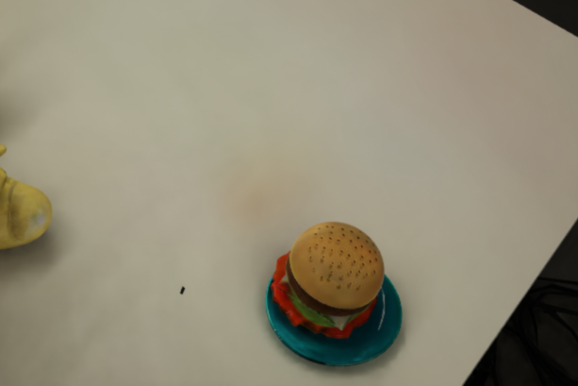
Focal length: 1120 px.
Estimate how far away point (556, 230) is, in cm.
91.2
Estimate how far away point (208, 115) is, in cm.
92.2
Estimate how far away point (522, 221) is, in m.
0.912
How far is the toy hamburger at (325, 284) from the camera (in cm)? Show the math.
Actual size ≈ 7.9 cm
Endpoints: (311, 331), (345, 223)
Apparent size = √((345 - 311)² + (331 - 223)²) = 113 px
Distance = focal length × actual size / apparent size = 1120 × 7.9 / 113 = 78.3 cm
